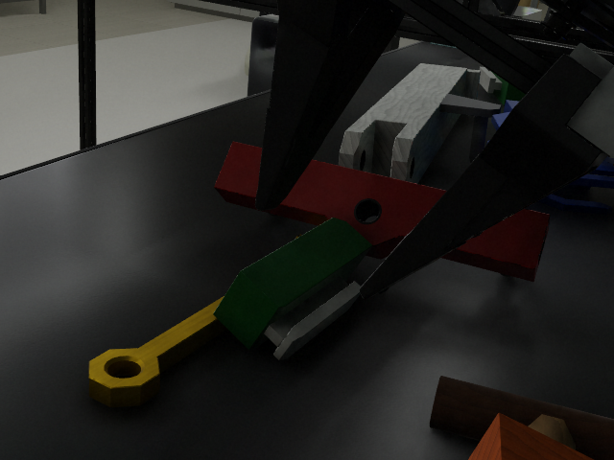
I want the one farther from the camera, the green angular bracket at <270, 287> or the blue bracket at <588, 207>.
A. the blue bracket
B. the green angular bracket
A.

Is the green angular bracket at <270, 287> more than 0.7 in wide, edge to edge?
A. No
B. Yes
B.

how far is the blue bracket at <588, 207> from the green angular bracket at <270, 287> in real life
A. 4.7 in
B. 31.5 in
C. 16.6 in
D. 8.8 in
D.

